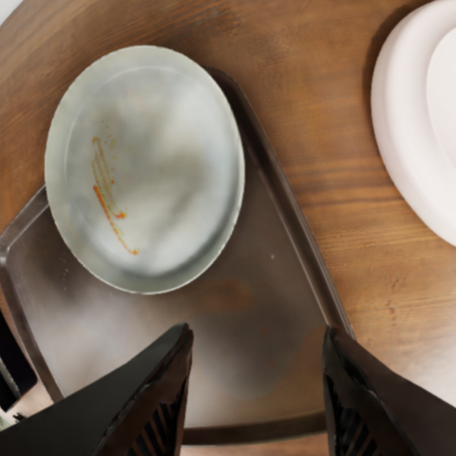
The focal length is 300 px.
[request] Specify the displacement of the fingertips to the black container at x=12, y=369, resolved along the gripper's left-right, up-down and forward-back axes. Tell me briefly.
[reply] Go 0.353 m left, 0.252 m down and 0.103 m forward.
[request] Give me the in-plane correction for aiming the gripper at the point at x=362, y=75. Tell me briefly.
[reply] The move is 0.063 m right and 0.093 m up.
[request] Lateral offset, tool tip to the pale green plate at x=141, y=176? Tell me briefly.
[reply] Roughly 0.094 m left.
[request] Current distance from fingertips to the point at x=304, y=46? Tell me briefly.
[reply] Approximately 0.187 m.
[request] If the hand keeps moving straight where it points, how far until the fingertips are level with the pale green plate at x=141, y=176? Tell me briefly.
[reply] About 0.137 m, forward only.
